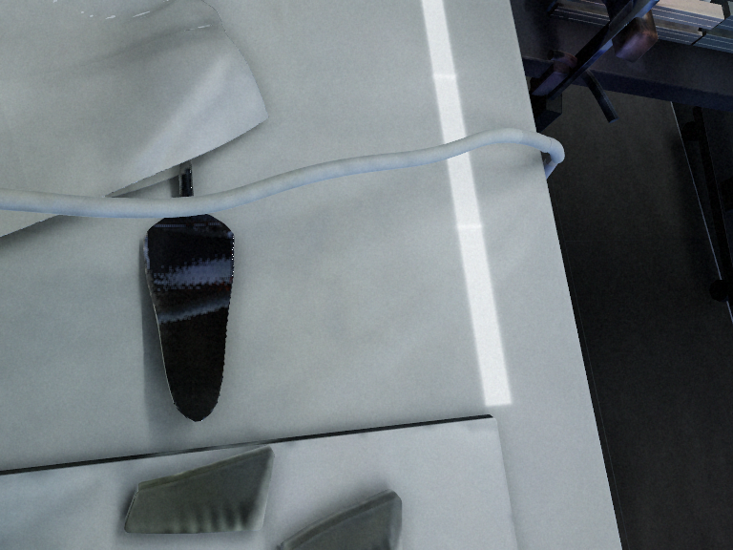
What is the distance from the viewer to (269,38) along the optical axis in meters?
0.33

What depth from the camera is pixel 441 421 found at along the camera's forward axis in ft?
0.96

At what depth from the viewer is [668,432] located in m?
1.35

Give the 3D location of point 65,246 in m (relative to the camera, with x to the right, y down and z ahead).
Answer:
(-0.152, -0.014, 0.265)

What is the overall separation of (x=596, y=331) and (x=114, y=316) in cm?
131.4

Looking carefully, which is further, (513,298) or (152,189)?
(513,298)

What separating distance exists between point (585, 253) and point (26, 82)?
137.1 cm

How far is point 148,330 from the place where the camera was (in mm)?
266

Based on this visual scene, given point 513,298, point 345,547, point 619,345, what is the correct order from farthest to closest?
1. point 619,345
2. point 513,298
3. point 345,547

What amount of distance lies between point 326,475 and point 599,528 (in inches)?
6.22

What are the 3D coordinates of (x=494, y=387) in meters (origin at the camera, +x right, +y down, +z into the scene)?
(0.072, 0.063, 0.311)

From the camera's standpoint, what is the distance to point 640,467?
1.31 m

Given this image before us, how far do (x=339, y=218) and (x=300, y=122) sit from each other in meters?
0.06

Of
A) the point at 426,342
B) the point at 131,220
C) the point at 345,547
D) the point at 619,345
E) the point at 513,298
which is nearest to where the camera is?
the point at 345,547

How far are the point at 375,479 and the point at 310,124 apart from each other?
0.666 feet

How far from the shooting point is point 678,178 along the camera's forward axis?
62.57 inches

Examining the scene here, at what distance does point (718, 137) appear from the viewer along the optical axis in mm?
1503

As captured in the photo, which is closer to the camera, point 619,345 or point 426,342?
point 426,342

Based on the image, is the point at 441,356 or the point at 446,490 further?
the point at 441,356

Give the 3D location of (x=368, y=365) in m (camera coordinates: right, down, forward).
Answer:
(0.001, 0.049, 0.294)

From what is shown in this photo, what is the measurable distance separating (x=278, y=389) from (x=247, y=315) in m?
0.04

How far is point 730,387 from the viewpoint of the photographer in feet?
4.73

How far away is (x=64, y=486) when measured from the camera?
23.4 cm
